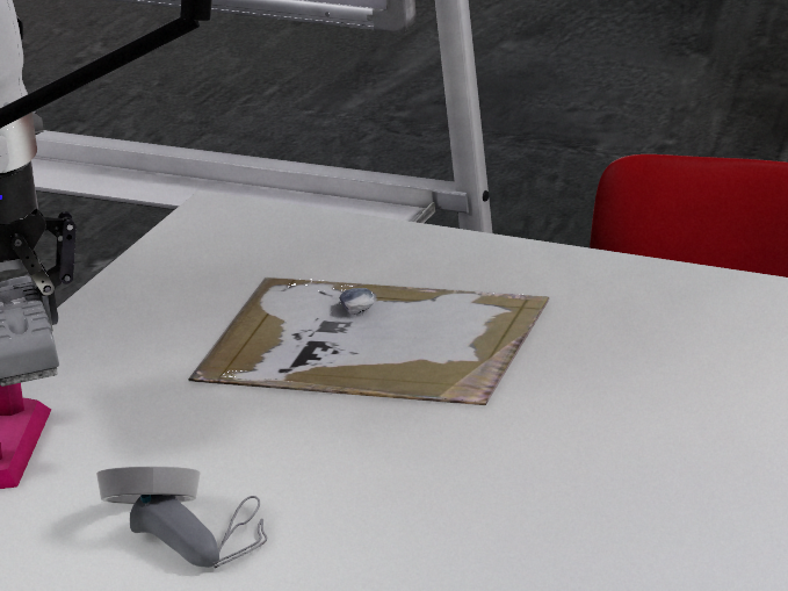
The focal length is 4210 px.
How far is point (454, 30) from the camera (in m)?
4.268
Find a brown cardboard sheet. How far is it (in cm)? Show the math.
Location: (359, 355)
Opposite edges: (226, 327), (518, 351)
Size in pixels = sqrt((518 - 226)^2 + (351 - 327)^2) = 293 px
Real size ≈ 29.2 cm
Distance = focal length * real size / size in pixels = 4210 * 29.2 / 293 = 419.6 cm
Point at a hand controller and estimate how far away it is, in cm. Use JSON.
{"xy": [178, 523], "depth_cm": 362.3}
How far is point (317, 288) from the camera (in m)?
4.071
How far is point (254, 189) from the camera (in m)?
4.447
